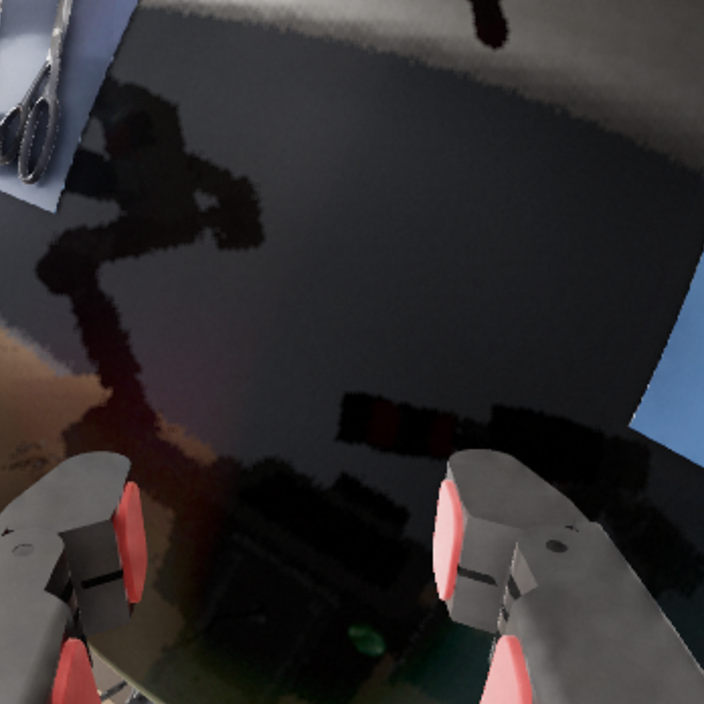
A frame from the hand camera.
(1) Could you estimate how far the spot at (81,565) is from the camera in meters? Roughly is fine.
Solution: 0.14
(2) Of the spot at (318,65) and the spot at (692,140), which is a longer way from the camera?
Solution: spot at (318,65)
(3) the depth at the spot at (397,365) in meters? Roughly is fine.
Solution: 0.28
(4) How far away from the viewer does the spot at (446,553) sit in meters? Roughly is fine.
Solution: 0.17
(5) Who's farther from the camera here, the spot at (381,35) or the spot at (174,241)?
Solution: spot at (174,241)
